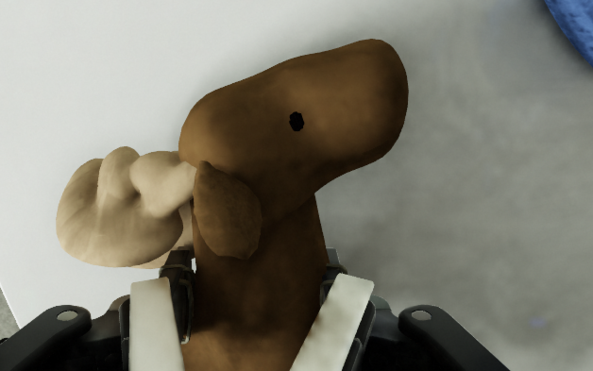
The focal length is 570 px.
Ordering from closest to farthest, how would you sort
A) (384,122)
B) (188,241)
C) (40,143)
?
(384,122) → (188,241) → (40,143)

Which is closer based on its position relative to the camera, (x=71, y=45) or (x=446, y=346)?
(x=446, y=346)

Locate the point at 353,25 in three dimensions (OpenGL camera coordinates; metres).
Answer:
(0.021, 0.058, -0.208)

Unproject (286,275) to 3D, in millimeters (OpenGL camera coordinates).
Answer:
(-3, -27, -171)

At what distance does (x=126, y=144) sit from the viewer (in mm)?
218

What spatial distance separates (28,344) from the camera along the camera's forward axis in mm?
138

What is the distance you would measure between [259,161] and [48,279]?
0.430 feet

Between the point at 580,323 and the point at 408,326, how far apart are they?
145 millimetres

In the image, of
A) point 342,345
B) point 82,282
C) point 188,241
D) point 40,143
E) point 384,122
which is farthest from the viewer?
point 82,282

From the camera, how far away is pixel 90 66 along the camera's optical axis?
208 mm

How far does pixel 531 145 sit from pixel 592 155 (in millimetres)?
26

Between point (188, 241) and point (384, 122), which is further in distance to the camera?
point (188, 241)

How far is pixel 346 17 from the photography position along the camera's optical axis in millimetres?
207

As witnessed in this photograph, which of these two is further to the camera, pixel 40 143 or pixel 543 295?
pixel 543 295

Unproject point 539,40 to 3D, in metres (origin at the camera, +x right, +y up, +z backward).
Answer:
(0.089, 0.053, -0.213)

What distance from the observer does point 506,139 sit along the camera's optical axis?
22.5 centimetres

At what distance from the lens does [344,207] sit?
231 millimetres

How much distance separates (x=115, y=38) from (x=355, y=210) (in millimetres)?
112

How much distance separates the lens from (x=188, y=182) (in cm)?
16.1

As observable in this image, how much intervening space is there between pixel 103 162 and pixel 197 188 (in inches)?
1.92

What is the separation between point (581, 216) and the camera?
0.778 ft

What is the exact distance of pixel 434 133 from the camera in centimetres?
22.3
